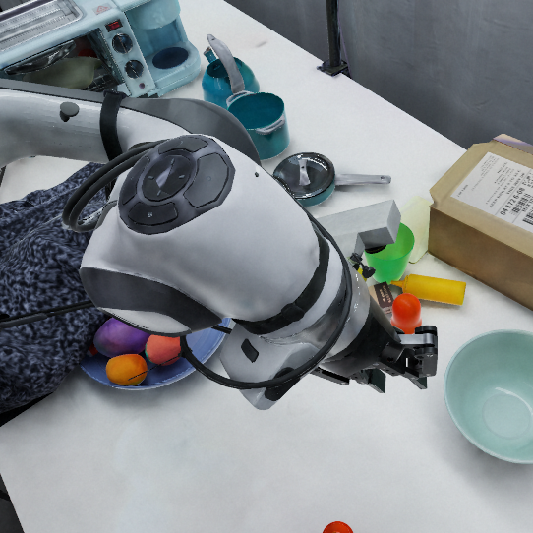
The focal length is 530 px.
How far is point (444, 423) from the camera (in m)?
0.69
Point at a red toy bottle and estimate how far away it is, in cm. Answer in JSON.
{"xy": [337, 531], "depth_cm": 54.3}
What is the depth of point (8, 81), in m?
0.40
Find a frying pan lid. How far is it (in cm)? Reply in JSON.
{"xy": [314, 175], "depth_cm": 94.1}
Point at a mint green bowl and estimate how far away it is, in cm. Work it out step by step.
Pixel: (521, 422)
Edge pixels: (519, 329), (519, 464)
Apparent size = 464 - 329 = 135 px
Actual size ≈ 16.2 cm
Distance = focal length * actual size / apparent size = 530 * 16.2 / 135 = 63.6 cm
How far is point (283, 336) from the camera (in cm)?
36.6
